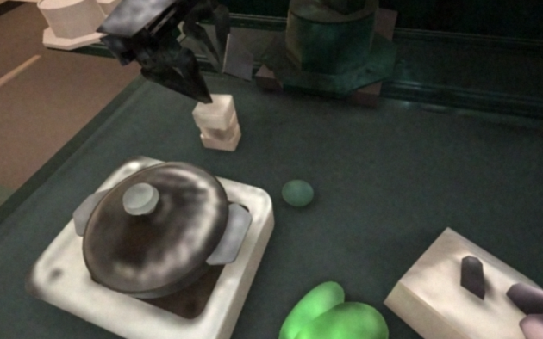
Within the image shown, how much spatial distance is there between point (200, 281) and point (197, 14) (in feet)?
0.873

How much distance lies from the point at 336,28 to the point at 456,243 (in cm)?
28.4

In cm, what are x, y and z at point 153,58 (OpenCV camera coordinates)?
(-10.2, -9.7, 24.3)

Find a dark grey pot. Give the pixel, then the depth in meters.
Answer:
(243,219), 0.224 meters

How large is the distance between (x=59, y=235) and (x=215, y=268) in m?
0.158

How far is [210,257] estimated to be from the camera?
8.13 inches

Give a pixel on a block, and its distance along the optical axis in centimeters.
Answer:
(219, 116), 32.6 centimeters

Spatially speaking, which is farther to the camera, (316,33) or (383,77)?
(383,77)

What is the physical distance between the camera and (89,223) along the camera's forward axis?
23.0 cm

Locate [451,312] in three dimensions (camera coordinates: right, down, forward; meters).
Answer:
(0.085, 0.068, 0.133)

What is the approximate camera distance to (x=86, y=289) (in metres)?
0.233

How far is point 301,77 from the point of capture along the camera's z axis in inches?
16.20

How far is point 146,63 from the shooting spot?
251 millimetres

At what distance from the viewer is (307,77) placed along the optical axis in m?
0.410

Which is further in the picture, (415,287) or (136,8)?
(136,8)

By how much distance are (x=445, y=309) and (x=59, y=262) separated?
29.4cm

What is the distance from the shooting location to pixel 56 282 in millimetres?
238

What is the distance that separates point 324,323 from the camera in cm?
21.8

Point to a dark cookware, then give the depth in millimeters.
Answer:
(134,218), 212 millimeters
